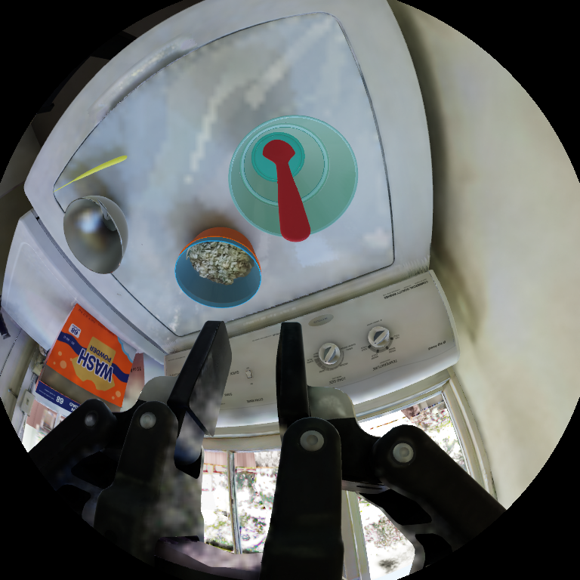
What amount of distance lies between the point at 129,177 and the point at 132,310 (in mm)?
297

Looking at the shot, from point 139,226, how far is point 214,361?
0.999 feet

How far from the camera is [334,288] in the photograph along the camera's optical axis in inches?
15.73

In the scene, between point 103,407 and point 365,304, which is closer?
point 103,407

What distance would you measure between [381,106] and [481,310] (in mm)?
393

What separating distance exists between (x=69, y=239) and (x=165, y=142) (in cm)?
20.6

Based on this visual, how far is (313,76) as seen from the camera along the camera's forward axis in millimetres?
158

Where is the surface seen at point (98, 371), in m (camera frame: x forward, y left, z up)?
(0.341, 0.465, -0.197)

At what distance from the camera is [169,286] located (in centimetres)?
34.3

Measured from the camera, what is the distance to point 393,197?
28.2cm

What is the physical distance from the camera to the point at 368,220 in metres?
0.304

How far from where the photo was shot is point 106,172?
7.45 inches

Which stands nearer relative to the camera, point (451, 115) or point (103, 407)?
point (103, 407)

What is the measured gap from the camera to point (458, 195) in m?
0.265

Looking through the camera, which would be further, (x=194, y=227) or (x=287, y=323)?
(x=194, y=227)

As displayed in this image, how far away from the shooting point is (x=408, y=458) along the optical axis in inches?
1.09

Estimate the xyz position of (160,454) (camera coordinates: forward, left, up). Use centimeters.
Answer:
(2.9, 2.6, -3.4)
